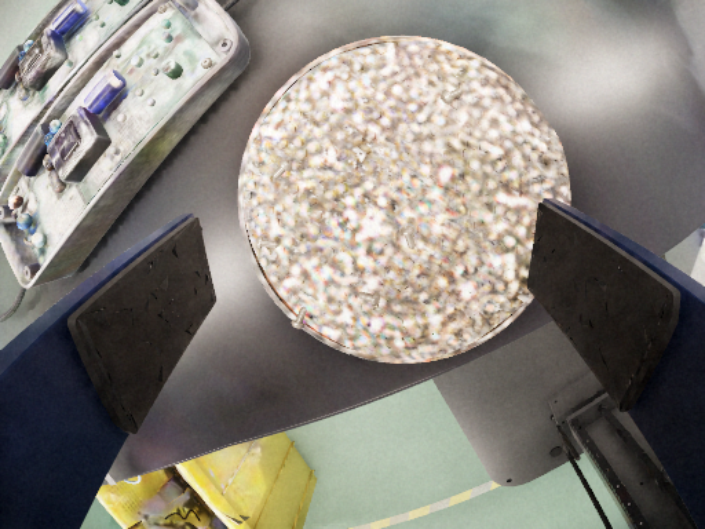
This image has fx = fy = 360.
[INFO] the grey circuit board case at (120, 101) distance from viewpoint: 14.0 centimetres
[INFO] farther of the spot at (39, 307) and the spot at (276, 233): the spot at (39, 307)
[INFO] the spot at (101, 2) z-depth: 13.2 centimetres
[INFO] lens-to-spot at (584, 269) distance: 6.3 centimetres
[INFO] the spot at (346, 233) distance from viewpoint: 14.1 centimetres
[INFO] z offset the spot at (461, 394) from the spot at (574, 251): 52.7 centimetres
